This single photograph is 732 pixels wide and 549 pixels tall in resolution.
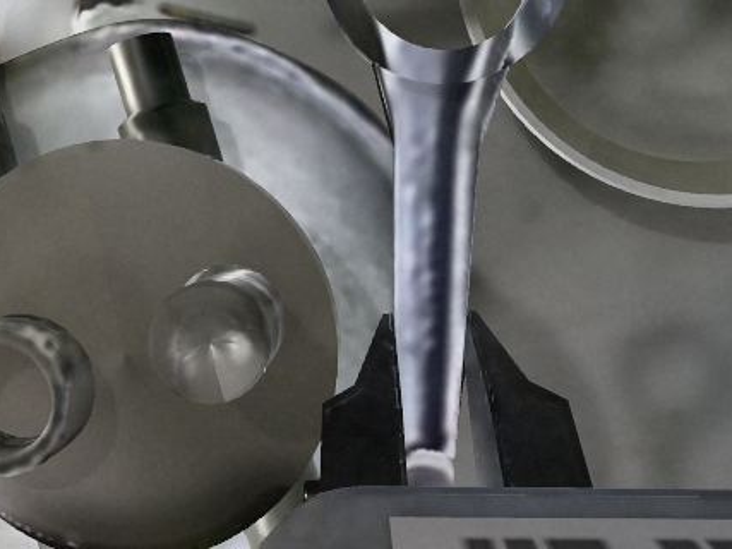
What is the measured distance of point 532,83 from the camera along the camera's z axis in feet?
1.436

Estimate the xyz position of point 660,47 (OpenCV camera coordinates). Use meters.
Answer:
(0.135, -0.104, 0.448)

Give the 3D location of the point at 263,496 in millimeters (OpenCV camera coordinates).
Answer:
(-24, 51, 224)

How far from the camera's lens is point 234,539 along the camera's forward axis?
10.33 inches

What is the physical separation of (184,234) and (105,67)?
0.062 meters

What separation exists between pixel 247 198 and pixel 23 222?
0.052m

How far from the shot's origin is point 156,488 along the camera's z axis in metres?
0.224

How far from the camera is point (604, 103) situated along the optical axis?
0.452m

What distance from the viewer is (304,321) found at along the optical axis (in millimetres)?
220

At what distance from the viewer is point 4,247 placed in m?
0.221

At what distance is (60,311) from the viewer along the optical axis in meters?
0.222

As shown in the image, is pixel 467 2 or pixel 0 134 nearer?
pixel 0 134

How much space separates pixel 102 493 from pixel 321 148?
0.331 ft

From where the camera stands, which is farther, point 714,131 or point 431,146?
point 714,131

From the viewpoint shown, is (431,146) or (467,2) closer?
(431,146)

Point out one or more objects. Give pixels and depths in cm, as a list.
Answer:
- connecting rod (450, 88): 16.7 cm

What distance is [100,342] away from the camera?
222 millimetres
